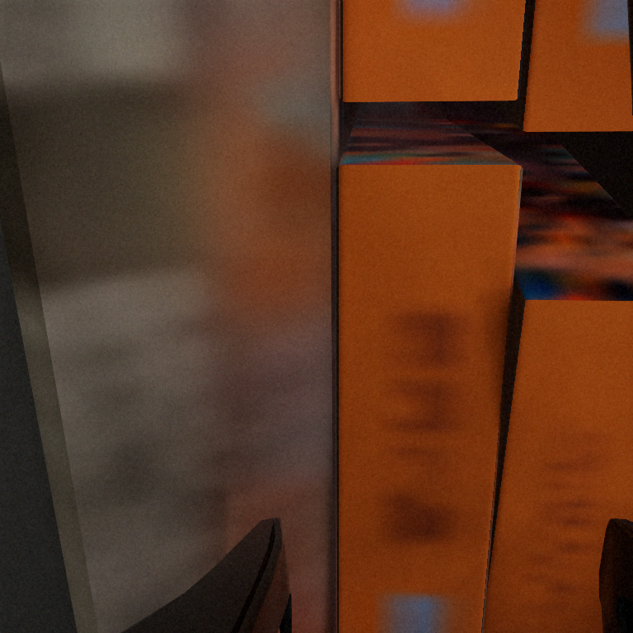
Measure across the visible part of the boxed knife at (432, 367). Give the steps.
True span ≈ 2.9 cm
Endpoints: (335, 367), (505, 367)
Span in pixels = 505 − 335 = 170 px
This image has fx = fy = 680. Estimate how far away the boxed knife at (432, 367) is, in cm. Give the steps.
Depth = focal length × true span / span in pixels = 680 × 2.9 / 170 = 11.6 cm
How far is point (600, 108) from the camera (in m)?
0.112
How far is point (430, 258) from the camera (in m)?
0.109
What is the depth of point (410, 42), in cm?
11.1
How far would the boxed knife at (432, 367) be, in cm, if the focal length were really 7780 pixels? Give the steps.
Depth = focal length × true span / span in pixels = 7780 × 2.9 / 170 = 132.7 cm
